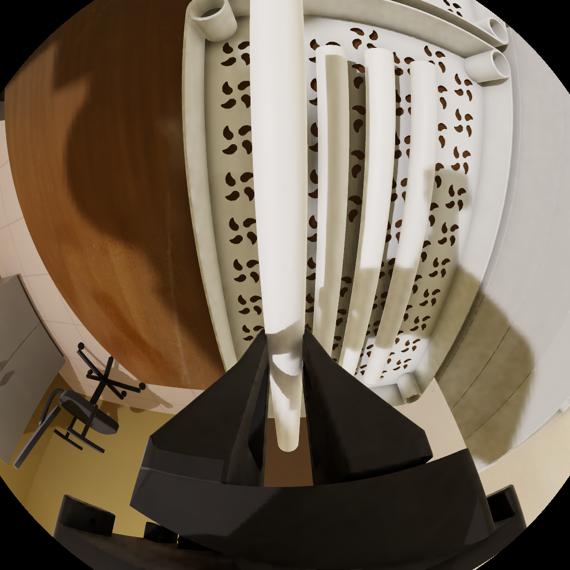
**Question:** Let me know whether pixel 417,148 is farther from the camera than 4 centimetres.
(A) No
(B) Yes
**Answer:** B

**Question:** Depth of the white rod at 280,245 from the viewer?
(A) 15 centimetres
(B) 30 centimetres
(C) 62 centimetres
(D) 7 centimetres
**Answer:** D

**Question:** What's the range from the camera to pixel 268,223?
(A) 7 centimetres
(B) 12 centimetres
**Answer:** A

**Question:** How far from the camera would you say pixel 365,38 is?
(A) 6 centimetres
(B) 12 centimetres
(C) 8 centimetres
**Answer:** C

**Question:** How far does pixel 421,215 lie from the point of view of this shot?
(A) 21 centimetres
(B) 12 centimetres
**Answer:** B

**Question:** Could you estimate how far pixel 378,249 is from the camera?
(A) 14 centimetres
(B) 30 centimetres
**Answer:** A

**Question:** Pixel 460,374 — depth?
(A) 8 centimetres
(B) 16 centimetres
**Answer:** B

